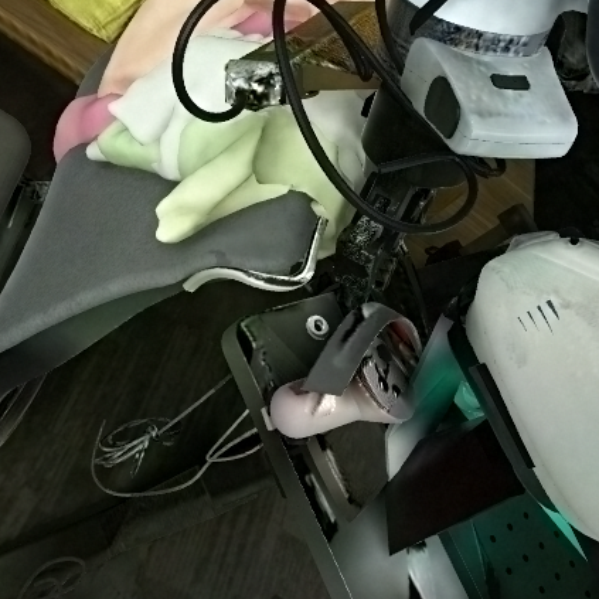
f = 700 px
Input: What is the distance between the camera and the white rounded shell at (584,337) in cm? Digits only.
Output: 37.6
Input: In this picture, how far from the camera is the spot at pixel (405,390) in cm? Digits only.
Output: 48.4
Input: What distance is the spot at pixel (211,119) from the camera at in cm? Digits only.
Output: 35.1
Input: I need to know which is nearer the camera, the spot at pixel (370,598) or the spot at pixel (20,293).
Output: spot at pixel (370,598)
